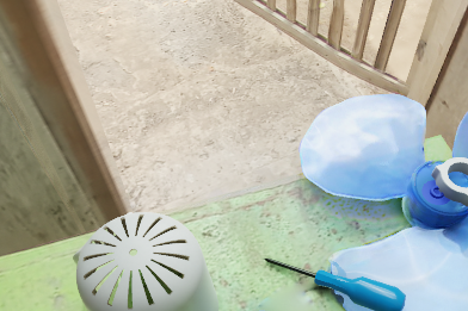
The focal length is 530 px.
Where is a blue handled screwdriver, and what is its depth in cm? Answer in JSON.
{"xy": [374, 290], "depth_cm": 51.4}
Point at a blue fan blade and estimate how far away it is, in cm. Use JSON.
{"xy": [449, 288], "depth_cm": 53.3}
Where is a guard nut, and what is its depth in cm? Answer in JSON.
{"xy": [453, 194], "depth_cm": 55.1}
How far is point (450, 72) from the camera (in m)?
1.148
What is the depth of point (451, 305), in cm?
52.5
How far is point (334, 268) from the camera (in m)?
0.558
